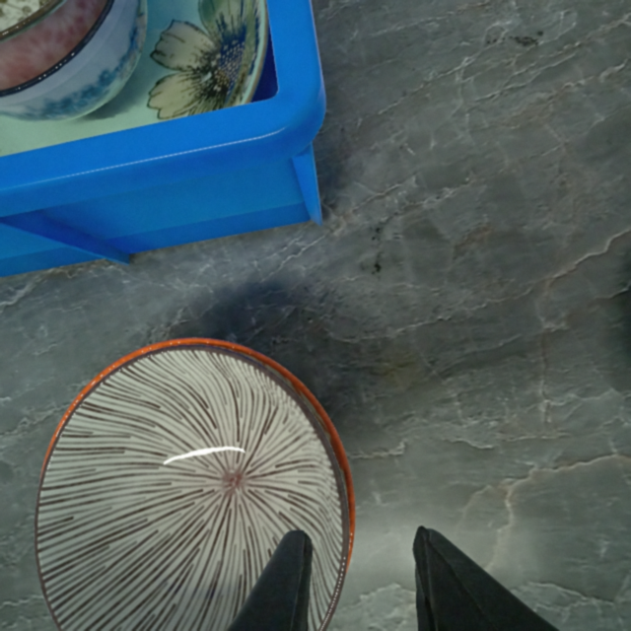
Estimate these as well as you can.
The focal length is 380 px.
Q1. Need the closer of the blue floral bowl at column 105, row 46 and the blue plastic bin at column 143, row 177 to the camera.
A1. The blue plastic bin.

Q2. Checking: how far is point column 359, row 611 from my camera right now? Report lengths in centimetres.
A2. 17.7 centimeters.

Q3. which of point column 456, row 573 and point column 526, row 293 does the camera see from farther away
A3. Point column 526, row 293.

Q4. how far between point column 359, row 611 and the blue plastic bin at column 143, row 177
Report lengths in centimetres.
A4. 20.1 centimeters.

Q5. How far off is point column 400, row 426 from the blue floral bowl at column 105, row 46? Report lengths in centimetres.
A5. 21.2 centimeters.

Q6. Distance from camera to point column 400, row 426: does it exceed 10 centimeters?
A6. Yes.

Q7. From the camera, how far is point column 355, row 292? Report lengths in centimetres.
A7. 19.7 centimeters.

